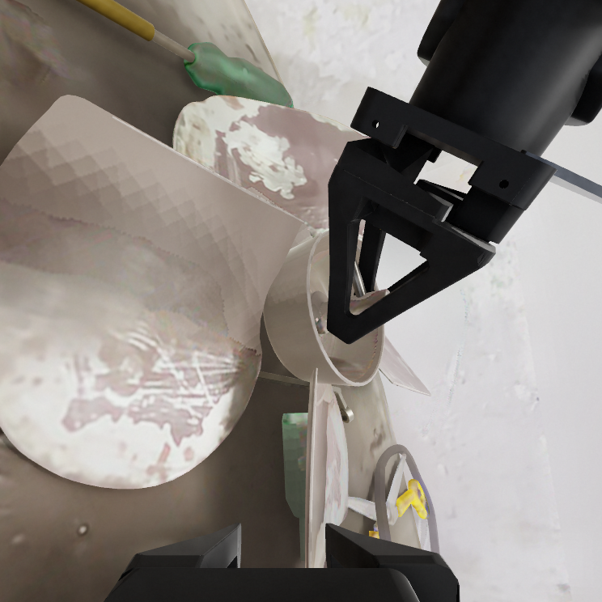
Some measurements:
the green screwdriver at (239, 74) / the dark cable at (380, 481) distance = 33.0 cm.
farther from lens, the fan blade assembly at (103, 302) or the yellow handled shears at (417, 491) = The yellow handled shears.
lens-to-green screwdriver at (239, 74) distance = 24.1 cm.
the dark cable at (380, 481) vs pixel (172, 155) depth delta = 17.5 cm.
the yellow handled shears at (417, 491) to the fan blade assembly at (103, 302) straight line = 35.3 cm.
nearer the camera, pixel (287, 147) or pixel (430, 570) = Pixel (430, 570).
